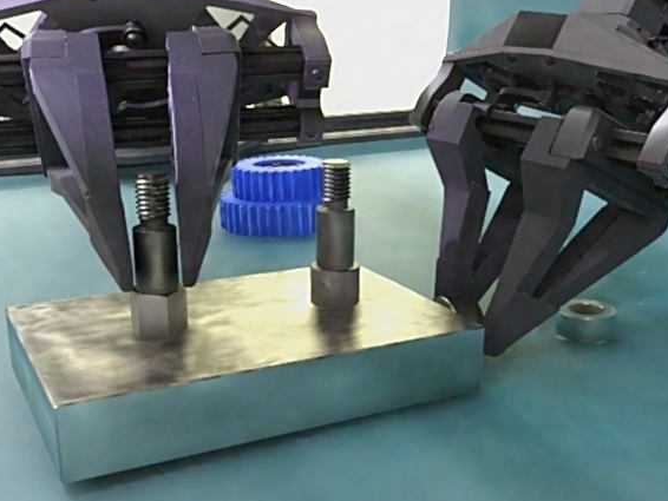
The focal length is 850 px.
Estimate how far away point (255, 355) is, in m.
0.277
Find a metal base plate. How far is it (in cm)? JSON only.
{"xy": [293, 357], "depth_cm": 27.5}
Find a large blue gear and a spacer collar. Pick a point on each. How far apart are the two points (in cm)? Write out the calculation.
Large blue gear: at (259, 222), depth ≈ 53.2 cm
Spacer collar: at (587, 328), depth ≈ 35.4 cm
Offset across the image ≈ 16.7 cm
Depth offset = 53.2 - 35.4 = 17.8 cm
Straight-line distance = sqrt(offset across the image^2 + depth offset^2) = sqrt(16.7^2 + 17.8^2) = 24.4 cm
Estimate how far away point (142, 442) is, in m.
0.254
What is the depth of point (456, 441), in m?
0.279
